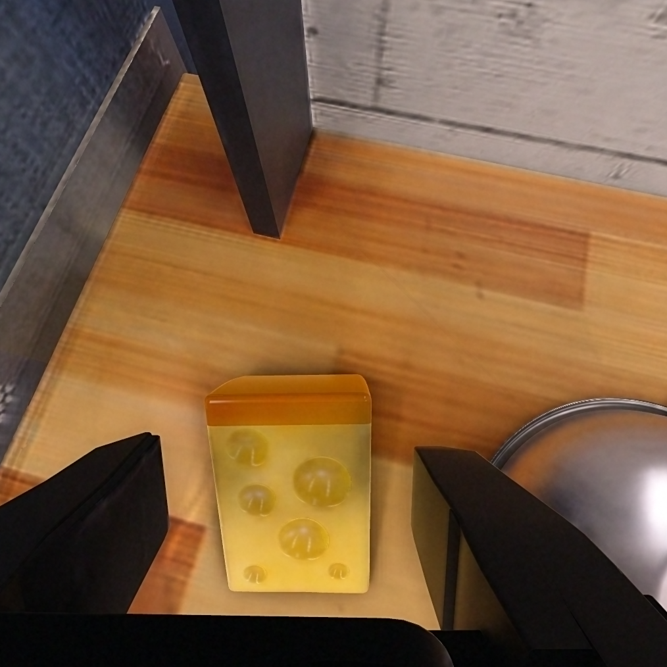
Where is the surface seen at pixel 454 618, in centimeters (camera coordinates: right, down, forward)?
(1.7, 4.1, 5.5)

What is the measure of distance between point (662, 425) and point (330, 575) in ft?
0.303

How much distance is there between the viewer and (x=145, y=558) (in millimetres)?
73

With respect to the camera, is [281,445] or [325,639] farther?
[281,445]

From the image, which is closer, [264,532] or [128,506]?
[128,506]

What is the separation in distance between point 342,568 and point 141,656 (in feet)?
0.326

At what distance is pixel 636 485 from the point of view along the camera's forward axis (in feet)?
0.280

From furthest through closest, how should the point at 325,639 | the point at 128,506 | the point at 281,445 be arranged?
the point at 281,445 > the point at 128,506 > the point at 325,639

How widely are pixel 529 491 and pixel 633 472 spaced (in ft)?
0.073

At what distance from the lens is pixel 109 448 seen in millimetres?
74

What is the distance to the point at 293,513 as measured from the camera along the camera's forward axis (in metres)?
0.094

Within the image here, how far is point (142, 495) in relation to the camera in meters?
0.072

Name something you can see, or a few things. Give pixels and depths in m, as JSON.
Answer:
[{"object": "yellow cheese wedge", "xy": [318, 498], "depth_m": 0.094}]

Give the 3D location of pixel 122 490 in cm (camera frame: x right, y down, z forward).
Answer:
(-3.5, 2.6, 6.5)

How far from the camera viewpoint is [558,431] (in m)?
0.106

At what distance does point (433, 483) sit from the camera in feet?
0.214

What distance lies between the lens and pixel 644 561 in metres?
0.079

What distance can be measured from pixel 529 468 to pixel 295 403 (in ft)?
0.211
